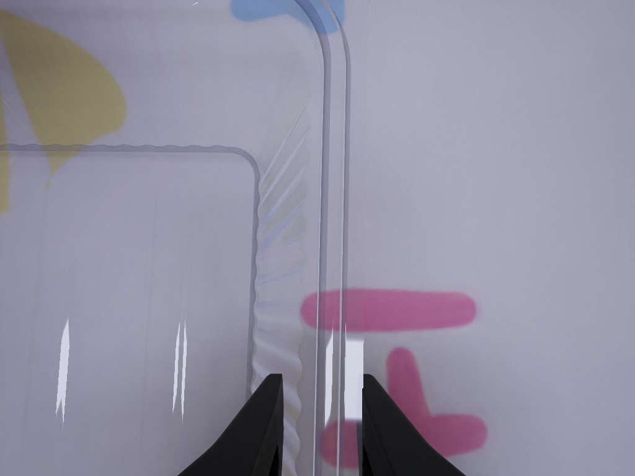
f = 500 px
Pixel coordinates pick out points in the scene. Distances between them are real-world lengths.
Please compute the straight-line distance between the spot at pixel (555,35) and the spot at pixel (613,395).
0.131 metres
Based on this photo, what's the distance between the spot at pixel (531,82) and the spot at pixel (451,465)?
0.159 metres
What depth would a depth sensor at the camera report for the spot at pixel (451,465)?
0.070 metres
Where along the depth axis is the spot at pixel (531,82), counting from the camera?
0.186 metres
